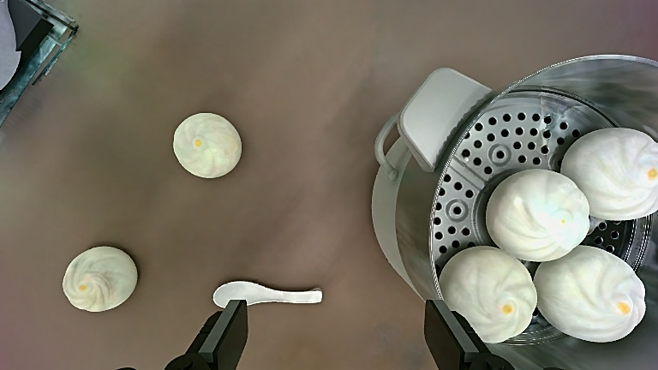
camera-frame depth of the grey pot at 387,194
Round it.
30 centimetres
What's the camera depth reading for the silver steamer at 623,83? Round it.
23 centimetres
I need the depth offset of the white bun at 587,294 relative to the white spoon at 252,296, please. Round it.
-16 centimetres
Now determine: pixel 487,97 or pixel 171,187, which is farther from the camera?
pixel 171,187
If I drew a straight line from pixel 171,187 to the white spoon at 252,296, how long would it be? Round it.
18 centimetres
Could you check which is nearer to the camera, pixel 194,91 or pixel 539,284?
pixel 539,284
